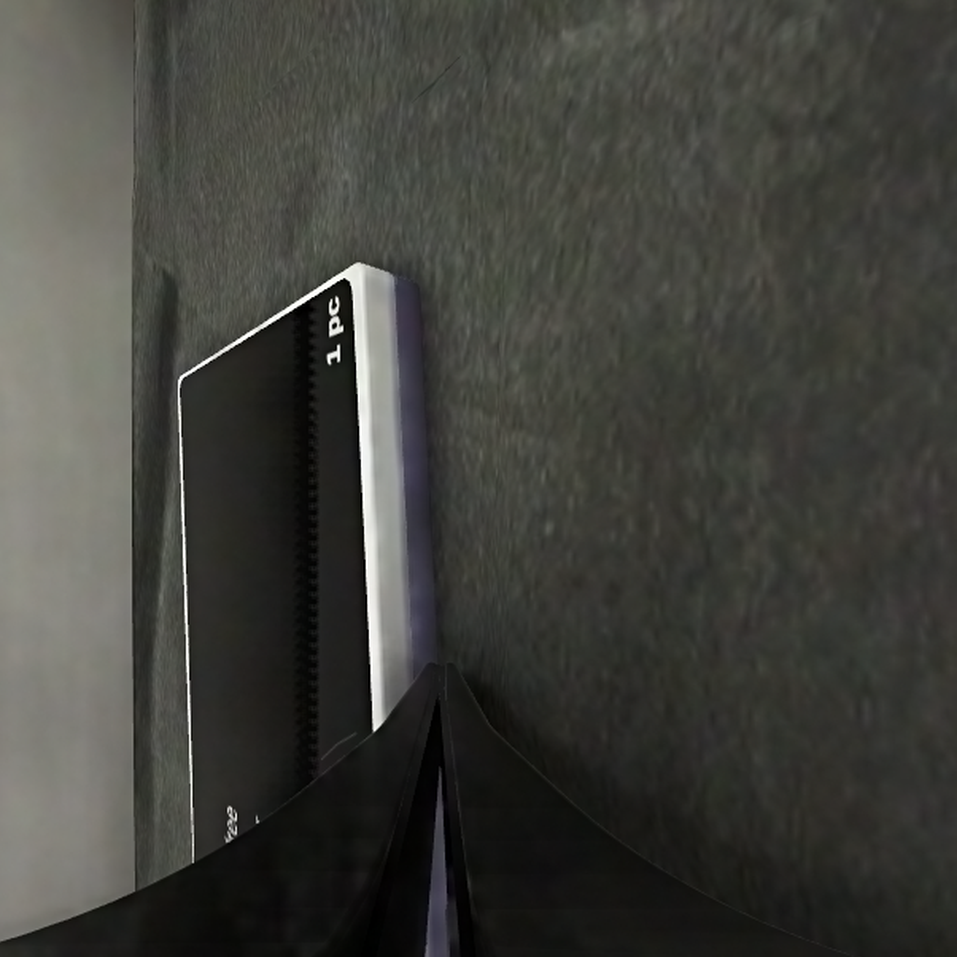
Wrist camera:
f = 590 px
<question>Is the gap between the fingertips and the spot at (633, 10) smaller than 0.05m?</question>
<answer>no</answer>
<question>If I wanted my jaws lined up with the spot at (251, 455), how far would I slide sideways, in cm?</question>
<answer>left: 5.1cm</answer>
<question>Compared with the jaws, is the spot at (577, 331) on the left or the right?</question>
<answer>right</answer>
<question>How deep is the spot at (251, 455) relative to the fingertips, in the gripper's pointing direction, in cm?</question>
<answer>5.9cm</answer>
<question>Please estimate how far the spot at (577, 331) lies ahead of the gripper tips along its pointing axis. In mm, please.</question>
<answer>27mm</answer>
